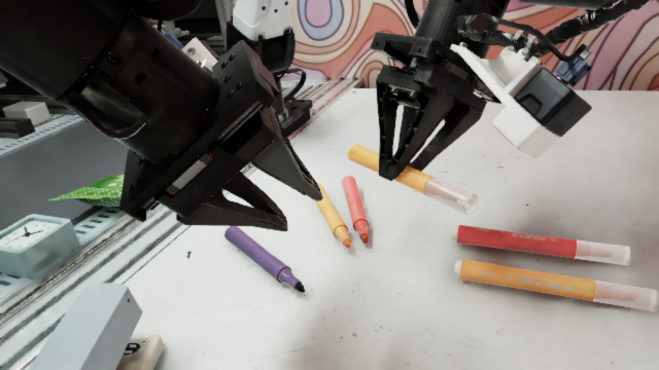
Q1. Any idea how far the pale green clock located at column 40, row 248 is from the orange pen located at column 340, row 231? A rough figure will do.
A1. 28 cm

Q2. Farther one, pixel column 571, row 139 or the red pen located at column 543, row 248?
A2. pixel column 571, row 139

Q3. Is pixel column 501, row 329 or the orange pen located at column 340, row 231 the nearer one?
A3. pixel column 501, row 329

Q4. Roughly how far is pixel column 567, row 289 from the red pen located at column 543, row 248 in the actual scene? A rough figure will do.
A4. 5 cm

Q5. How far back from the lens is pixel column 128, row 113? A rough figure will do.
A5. 21 cm

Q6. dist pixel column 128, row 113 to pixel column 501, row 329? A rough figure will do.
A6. 27 cm

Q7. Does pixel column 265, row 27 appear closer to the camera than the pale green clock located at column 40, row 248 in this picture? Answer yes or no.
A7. no

